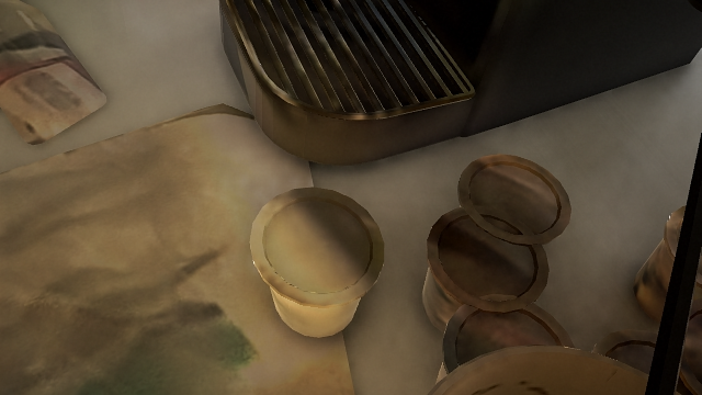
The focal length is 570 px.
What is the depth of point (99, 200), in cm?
29.3
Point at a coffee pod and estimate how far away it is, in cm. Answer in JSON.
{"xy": [505, 192], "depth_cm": 27.0}
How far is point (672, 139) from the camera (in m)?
0.373
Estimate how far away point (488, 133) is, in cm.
35.9
